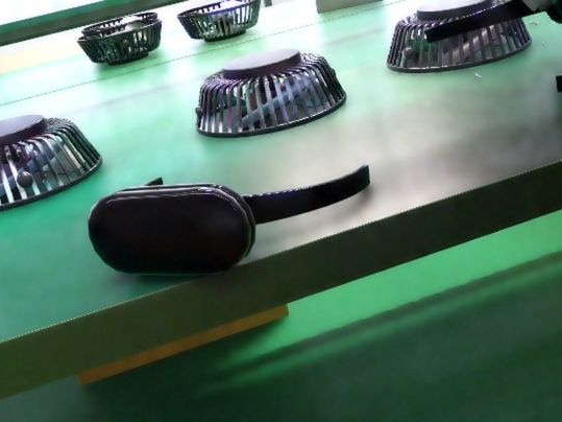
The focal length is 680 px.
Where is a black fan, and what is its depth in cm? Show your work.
Location: (121, 55)
Endpoints: (85, 53), (160, 34)
Size in pixels = sqrt((160 - 85)**2 + (53 - 34)**2) = 77 px
True size ~ 12.6 cm
Distance = focal length * true size / size in pixels = 680 * 12.6 / 77 = 111.3 cm
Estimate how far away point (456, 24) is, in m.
0.602
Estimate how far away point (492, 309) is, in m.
1.641
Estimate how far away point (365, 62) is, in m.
0.773
